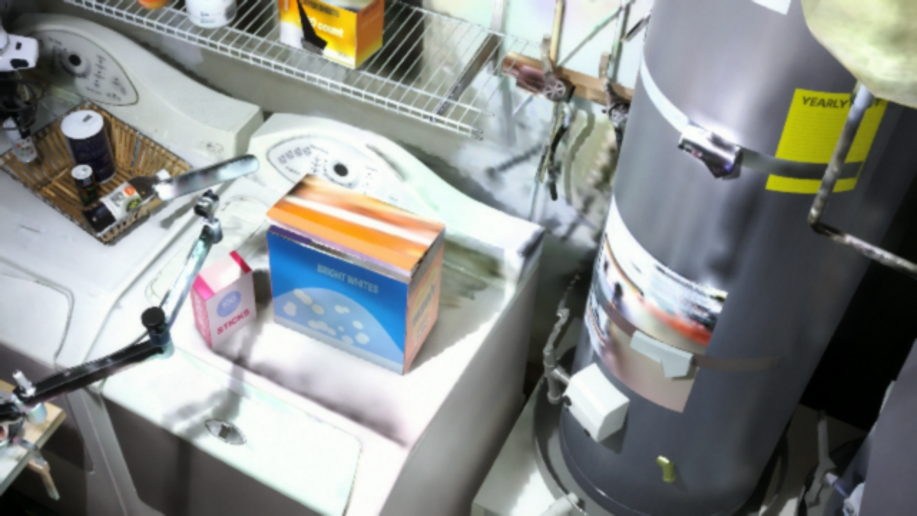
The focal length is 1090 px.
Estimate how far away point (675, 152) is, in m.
1.68
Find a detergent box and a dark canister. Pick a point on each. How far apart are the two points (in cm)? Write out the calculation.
Detergent box: pixel (389, 271), depth ≈ 203.2 cm
Dark canister: pixel (99, 154), depth ≈ 228.2 cm
Difference across the image ≈ 66.6 cm
Depth difference = 228.2 − 203.2 = 25.0 cm
Distance = √(difference across the image² + depth difference²) = √(66.6² + 25.0²) = 71.1 cm
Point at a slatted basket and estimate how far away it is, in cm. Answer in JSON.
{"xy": [59, 184], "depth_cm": 233.1}
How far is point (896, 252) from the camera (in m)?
2.22
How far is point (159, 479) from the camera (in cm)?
226.4
